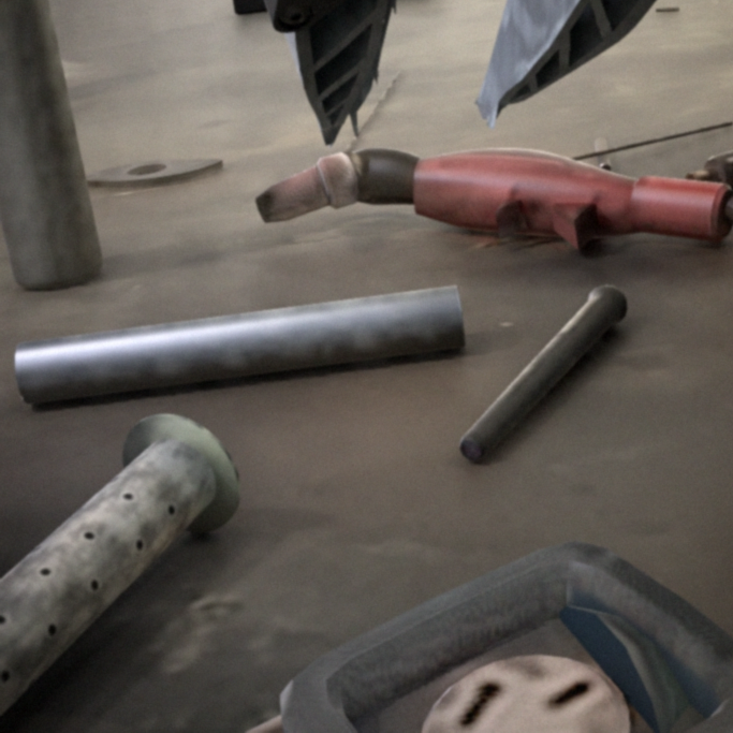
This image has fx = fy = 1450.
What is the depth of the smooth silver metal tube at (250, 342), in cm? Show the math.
True span ≈ 15.7 cm
Endpoints: (15, 374), (462, 315)
Span in pixels = √((462 - 15)² + (374 - 315)²) = 451 px
Distance = focal length · true span / span in pixels = 1450 · 15.7 / 451 = 50.5 cm
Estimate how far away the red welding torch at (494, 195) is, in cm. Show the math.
True span ≈ 3.8 cm
Endpoints: (492, 231), (499, 148)
Span in pixels = √((499 - 492)² + (231 - 148)²) = 83 px
Distance = focal length · true span / span in pixels = 1450 · 3.8 / 83 = 66.4 cm
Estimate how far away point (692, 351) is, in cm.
48.8
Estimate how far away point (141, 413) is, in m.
0.497
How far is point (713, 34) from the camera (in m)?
1.012
